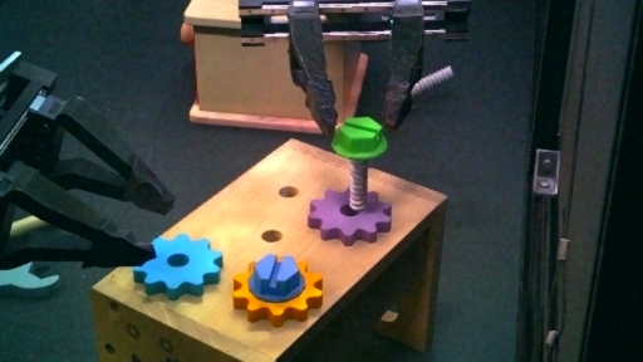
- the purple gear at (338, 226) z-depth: 0.750 meters
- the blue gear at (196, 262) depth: 0.718 meters
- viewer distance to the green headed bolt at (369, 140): 0.725 meters
